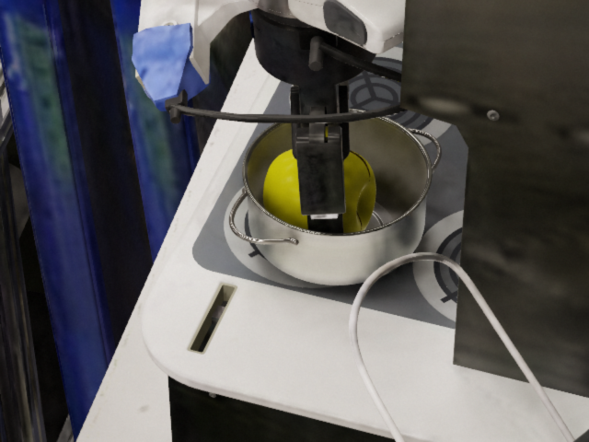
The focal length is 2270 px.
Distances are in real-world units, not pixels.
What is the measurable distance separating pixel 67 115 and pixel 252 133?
94.7cm

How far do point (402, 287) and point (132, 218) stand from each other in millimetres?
1310

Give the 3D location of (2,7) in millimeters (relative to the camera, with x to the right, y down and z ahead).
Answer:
(-306, -223, 2380)

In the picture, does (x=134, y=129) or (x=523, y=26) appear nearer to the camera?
(x=523, y=26)

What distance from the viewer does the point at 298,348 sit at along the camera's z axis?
140.6 cm

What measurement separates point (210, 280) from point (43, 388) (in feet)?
6.055

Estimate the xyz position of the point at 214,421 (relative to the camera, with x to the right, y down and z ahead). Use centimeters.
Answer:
(-5.3, 13.3, 150.8)

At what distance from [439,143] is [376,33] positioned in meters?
0.226

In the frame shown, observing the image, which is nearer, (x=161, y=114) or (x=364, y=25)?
(x=364, y=25)

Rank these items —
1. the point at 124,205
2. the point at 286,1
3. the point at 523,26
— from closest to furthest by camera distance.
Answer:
the point at 523,26, the point at 286,1, the point at 124,205

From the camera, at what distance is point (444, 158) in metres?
1.533

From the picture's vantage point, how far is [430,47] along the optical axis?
4.044 feet

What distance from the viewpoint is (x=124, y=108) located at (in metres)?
2.641

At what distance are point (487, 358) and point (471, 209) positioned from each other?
0.121m

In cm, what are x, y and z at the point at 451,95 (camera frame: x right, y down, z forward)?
(8.6, -6.9, 125.0)

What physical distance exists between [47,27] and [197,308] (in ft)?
3.314

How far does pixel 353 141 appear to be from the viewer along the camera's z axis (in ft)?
4.916

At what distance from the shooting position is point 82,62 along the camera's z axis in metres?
2.480

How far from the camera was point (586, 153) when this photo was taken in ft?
4.087

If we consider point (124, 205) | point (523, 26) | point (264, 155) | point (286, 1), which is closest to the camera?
point (523, 26)

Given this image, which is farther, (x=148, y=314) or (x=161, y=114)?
(x=161, y=114)

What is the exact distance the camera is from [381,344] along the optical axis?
140.8cm

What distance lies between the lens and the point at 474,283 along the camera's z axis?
4.402 feet
